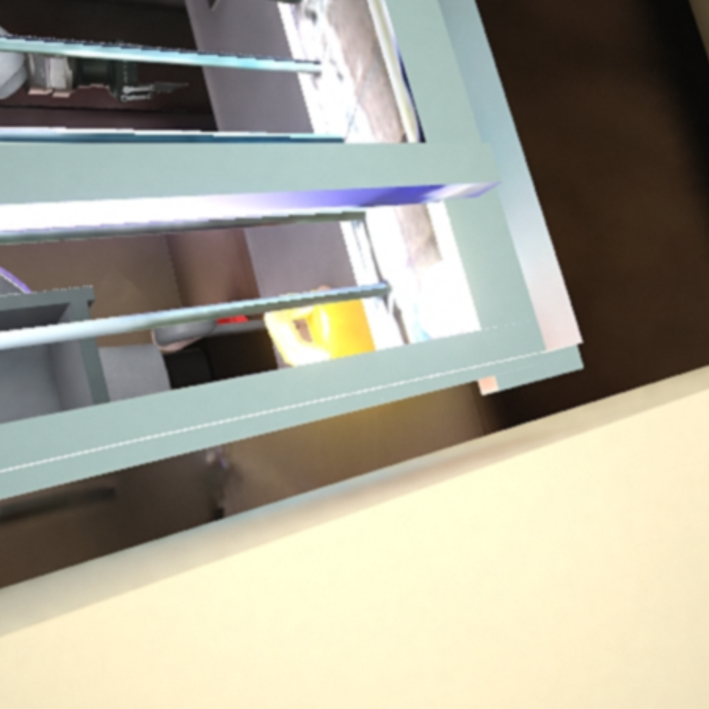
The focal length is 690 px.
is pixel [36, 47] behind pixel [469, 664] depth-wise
yes
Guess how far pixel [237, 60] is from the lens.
About 734 mm.
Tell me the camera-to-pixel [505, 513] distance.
Around 507 mm.
